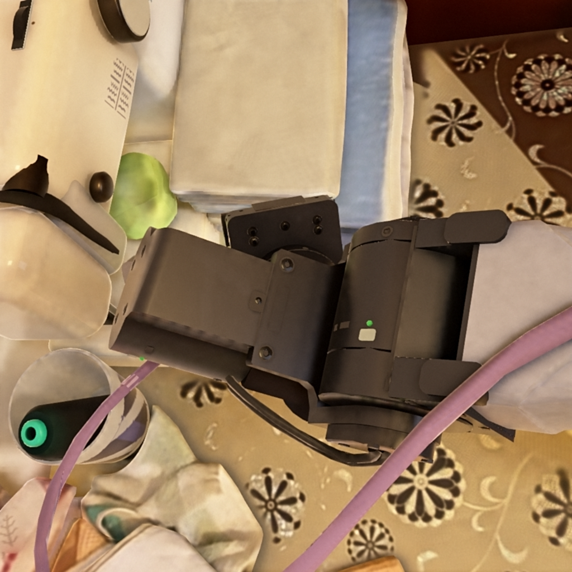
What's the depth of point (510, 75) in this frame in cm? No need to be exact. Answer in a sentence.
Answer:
From where the picture was taken, point (510, 75) is about 68 centimeters away.
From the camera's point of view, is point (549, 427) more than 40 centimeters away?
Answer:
no
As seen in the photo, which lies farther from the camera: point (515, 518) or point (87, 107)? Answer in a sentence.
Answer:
Of the two, point (515, 518) and point (87, 107), the farther is point (515, 518).
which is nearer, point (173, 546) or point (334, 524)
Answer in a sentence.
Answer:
Between point (173, 546) and point (334, 524), the lens is nearest to point (334, 524).
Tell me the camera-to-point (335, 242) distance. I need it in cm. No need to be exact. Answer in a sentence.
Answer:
Point (335, 242) lies at roughly 39 centimeters from the camera.
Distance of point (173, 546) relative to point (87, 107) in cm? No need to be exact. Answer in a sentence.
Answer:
A straight line from point (87, 107) to point (173, 546) would be 35 centimeters long.
